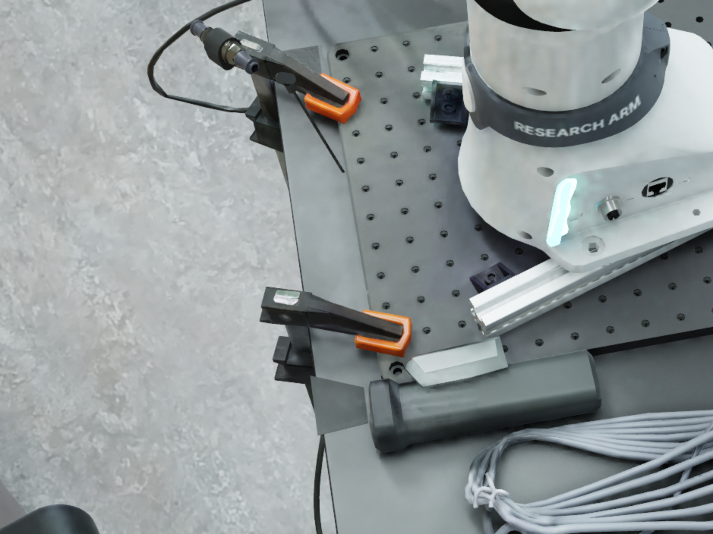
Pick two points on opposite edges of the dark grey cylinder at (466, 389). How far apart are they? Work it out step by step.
Real size ~ 15.8 cm
Endpoints: (367, 409), (595, 364)
Size in pixels = sqrt((595 - 367)**2 + (409 - 364)**2) = 232 px
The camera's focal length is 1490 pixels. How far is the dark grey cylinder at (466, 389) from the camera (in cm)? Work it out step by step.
Distance from the camera = focal length * real size / size in pixels = 1490 * 15.8 / 232 = 101.5 cm
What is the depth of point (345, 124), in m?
1.145
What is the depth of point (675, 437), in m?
1.025
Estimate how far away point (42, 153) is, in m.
2.055
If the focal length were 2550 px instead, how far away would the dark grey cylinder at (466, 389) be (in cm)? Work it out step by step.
Distance from the camera = focal length * real size / size in pixels = 2550 * 15.8 / 232 = 173.7 cm
